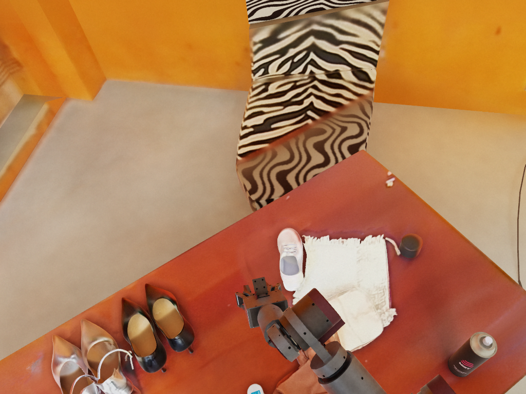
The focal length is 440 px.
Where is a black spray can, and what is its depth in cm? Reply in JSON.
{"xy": [481, 340], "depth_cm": 87.0}
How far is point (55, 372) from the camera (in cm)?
106.3
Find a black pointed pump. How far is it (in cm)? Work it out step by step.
Location: (172, 328)
Opposite edges: (156, 325), (180, 311)
Size in pixels = √((180 − 156)² + (325 − 311)²) = 28 px
Real size ≈ 6.6 cm
Depth = focal length × real size ÷ size in pixels = 440 × 6.6 ÷ 28 = 103.7 cm
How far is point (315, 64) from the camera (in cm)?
202.0
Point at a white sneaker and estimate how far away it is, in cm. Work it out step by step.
Location: (285, 241)
Opposite edges: (288, 227), (294, 290)
Size in pixels = √((294 − 288)² + (290 − 227)²) = 63 px
Real size ≈ 17.8 cm
Depth = focal length × real size ÷ size in pixels = 440 × 17.8 ÷ 63 = 124.3 cm
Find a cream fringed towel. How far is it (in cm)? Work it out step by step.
Location: (331, 270)
Opposite edges: (302, 283), (389, 282)
Size in pixels = √((389 − 302)² + (283 − 282)²) = 87 px
Real size ≈ 22.2 cm
Depth = focal length × real size ÷ size in pixels = 440 × 22.2 ÷ 87 = 112.3 cm
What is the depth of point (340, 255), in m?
1.178
